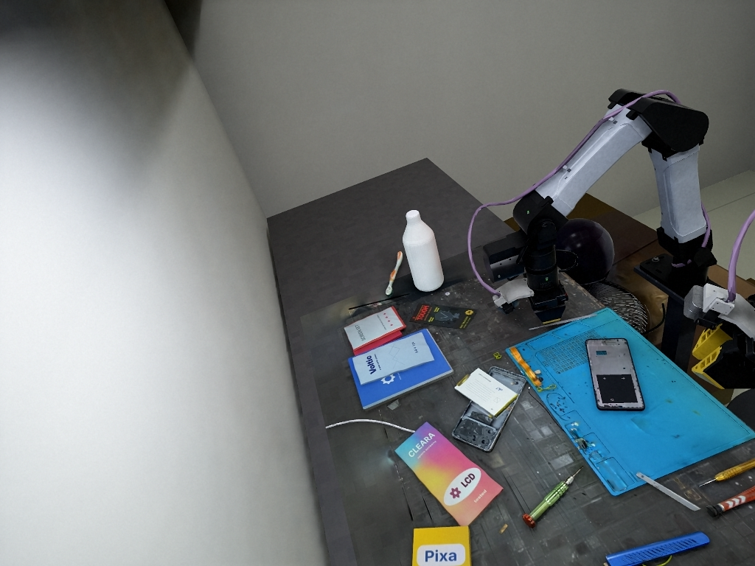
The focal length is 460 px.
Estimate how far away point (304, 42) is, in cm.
167.1
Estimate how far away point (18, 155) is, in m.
0.36
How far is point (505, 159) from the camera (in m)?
2.15
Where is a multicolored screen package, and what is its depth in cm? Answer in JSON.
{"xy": [432, 458], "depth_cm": 79.8}
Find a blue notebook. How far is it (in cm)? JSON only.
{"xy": [393, 383], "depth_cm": 94.9}
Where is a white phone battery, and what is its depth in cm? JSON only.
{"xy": [483, 394], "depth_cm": 86.9}
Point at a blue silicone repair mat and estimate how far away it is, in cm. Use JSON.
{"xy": [693, 423], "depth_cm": 73.3}
